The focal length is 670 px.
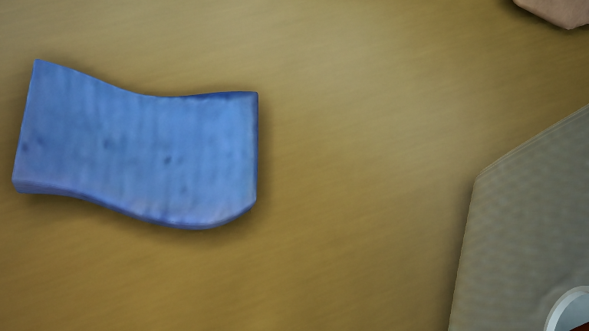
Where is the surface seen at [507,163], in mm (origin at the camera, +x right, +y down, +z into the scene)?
(99, -1, 312)

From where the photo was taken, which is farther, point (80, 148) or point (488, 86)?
point (488, 86)

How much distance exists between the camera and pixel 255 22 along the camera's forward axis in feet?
1.17

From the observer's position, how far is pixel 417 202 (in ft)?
1.14

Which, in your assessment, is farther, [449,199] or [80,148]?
[449,199]

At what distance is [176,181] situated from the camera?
0.30 metres

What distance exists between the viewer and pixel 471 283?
12.04 inches

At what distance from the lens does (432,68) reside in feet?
1.22

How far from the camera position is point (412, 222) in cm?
34.2

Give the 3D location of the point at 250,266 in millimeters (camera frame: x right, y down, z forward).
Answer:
(-21, 47, 316)

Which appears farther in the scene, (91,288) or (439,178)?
(439,178)

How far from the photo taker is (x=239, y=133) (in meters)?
0.32

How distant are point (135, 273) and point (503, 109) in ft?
0.71

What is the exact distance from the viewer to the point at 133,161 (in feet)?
1.00

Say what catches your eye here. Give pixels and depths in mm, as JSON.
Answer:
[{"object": "blue sponge", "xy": [87, 144], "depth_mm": 301}]

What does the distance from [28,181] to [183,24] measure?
0.380 feet

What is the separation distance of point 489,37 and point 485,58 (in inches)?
0.57
